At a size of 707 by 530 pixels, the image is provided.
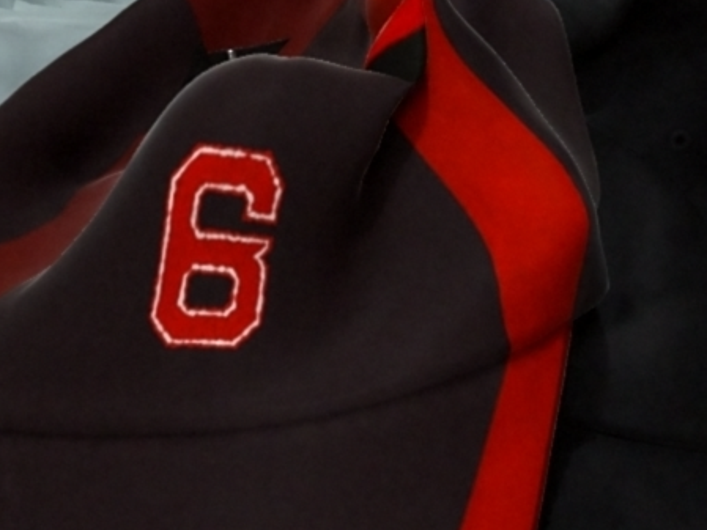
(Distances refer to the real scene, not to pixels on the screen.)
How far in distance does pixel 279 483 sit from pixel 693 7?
22.4 centimetres

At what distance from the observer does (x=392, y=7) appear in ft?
1.890

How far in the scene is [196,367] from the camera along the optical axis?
1.776ft

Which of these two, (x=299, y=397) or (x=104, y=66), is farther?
(x=104, y=66)

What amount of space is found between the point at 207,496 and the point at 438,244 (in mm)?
85

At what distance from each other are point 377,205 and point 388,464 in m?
0.066

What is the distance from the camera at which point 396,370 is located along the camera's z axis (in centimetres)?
54.3

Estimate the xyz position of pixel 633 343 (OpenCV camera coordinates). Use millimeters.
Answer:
(72, 20, 594)

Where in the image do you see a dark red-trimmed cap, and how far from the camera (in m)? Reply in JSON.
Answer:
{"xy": [202, 488], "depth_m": 0.531}

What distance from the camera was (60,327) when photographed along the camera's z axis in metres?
0.557

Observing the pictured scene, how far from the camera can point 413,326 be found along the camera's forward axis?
550 millimetres

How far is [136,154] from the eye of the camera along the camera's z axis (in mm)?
561

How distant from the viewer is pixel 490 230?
1.827ft

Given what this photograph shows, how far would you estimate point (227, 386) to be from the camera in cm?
54.0

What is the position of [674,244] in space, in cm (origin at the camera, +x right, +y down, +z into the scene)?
(8.5, -0.5, 61.0)

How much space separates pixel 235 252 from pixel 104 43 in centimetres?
14.9
